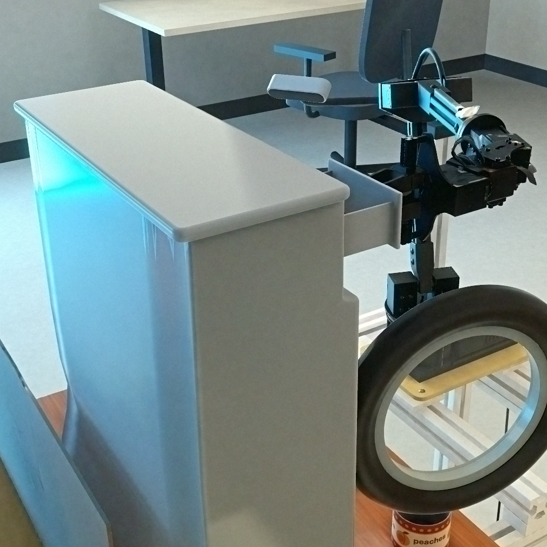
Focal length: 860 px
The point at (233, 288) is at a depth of 61.0cm.
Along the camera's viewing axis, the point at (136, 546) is 84.6cm out.
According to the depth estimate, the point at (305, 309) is 65.4cm from the camera.
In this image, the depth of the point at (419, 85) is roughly 101.6cm.
